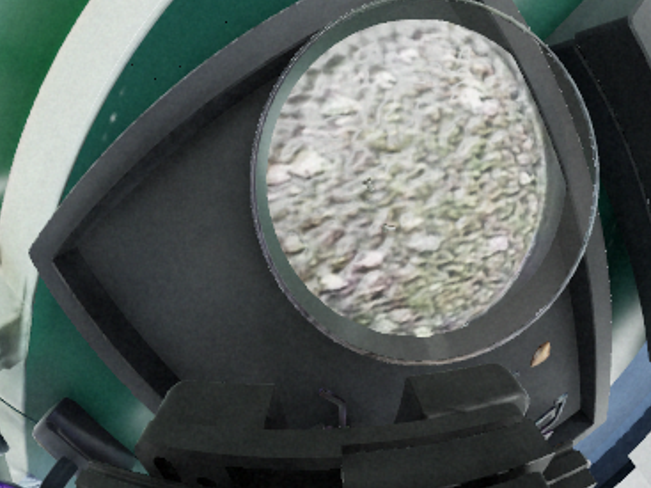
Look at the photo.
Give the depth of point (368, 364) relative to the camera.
Point (368, 364) sits about 13.3 cm away.
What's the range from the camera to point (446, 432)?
I'd say 3.5 cm.
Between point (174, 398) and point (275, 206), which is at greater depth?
Point (275, 206) is more distant.
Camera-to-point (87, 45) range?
Approximately 9.6 cm.
